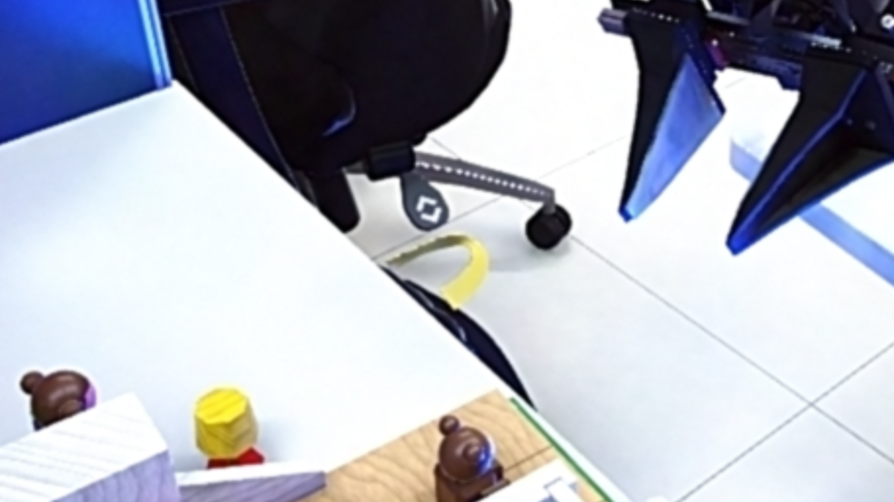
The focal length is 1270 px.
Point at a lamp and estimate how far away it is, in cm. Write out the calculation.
Pixel: (226, 442)
Opposite edges: (194, 432), (258, 423)
Apparent span = sqrt((258 - 194)^2 + (432 - 423)^2) = 65 px
Actual span ≈ 2.3 cm
Depth = focal length * actual span / apparent span = 1270 * 2.3 / 65 = 44.9 cm
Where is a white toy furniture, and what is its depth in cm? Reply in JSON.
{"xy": [87, 467], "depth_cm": 32.3}
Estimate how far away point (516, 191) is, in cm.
174.6
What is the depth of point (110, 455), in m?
0.327
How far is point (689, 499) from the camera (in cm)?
143.3
